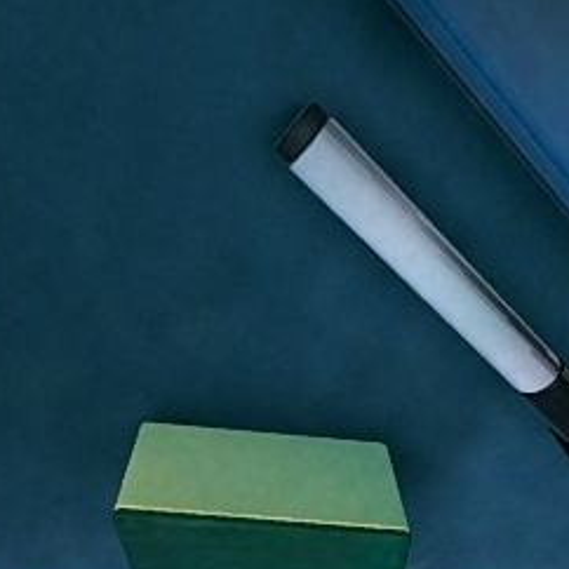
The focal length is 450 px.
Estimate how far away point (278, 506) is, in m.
0.101
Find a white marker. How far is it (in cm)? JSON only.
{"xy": [534, 367], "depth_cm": 9.5}
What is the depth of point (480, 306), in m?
0.088
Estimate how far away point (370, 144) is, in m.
0.083
